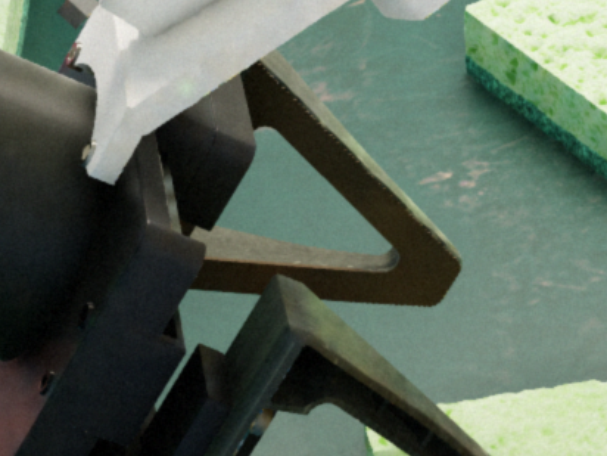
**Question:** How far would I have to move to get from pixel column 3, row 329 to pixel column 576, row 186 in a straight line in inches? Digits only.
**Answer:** 9.7

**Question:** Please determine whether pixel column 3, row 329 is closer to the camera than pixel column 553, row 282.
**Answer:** Yes

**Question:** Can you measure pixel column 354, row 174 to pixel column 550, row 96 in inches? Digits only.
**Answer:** 6.1

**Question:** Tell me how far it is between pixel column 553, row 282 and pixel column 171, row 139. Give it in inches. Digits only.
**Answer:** 7.5

